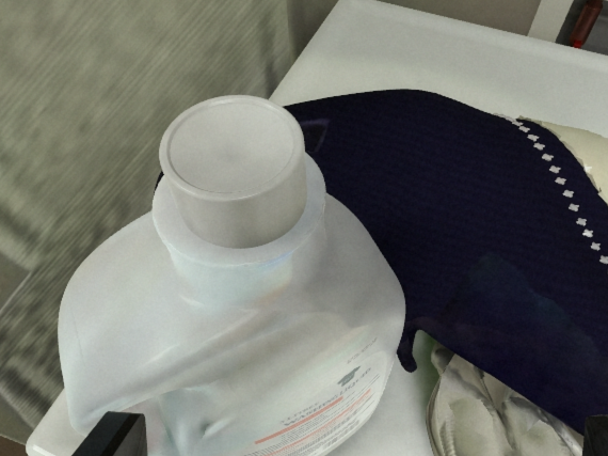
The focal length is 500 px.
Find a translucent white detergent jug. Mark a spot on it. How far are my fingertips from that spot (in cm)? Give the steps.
Where the fingertips would meet: pixel (359, 423), depth ≈ 11.1 cm
Translucent white detergent jug: pixel (158, 304), depth ≈ 19.1 cm
Forward = object depth − fingertip depth = 19.1 − 11.1 = 8.0 cm
Right of the fingertips ≈ -7.1 cm
Down from the fingertips ≈ -1.4 cm
Total distance = √(forward² + right² + down²) = √(8.0² + (-7.1)² + (-1.4)²) = 10.8 cm
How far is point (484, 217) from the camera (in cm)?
29.7
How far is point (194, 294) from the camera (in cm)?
18.7
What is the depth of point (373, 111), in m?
0.339
